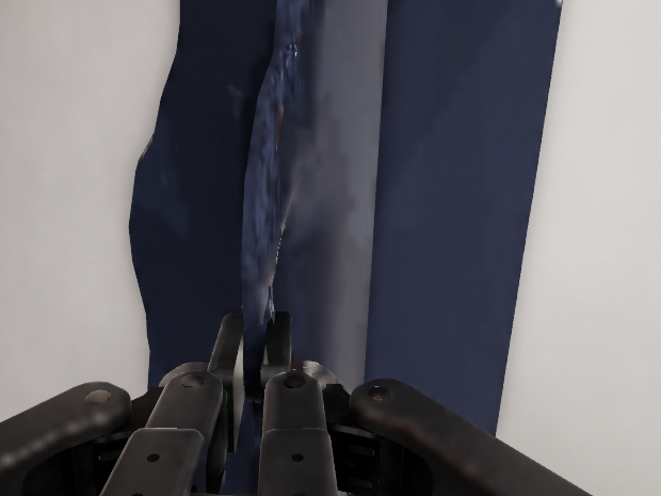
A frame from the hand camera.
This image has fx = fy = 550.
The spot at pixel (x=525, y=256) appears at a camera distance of 12.8 inches.
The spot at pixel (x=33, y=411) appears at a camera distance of 4.2 inches.
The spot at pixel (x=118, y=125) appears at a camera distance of 11.4 inches.
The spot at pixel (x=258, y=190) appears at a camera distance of 5.6 inches.
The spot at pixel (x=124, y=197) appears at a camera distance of 11.9 inches.
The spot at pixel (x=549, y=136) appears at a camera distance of 12.0 inches.
